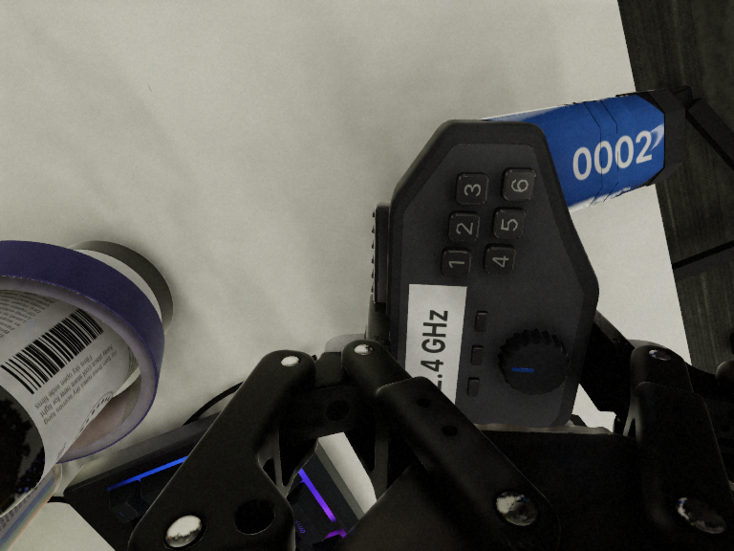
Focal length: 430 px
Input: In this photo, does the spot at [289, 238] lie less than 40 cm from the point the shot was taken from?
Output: Yes
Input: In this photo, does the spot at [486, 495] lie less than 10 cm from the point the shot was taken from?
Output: Yes
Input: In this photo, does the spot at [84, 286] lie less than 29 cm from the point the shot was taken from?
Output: Yes
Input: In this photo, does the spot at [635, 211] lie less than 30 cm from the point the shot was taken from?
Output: Yes
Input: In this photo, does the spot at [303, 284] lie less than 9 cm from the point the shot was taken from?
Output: No
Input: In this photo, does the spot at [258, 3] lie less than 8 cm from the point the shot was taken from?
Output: No
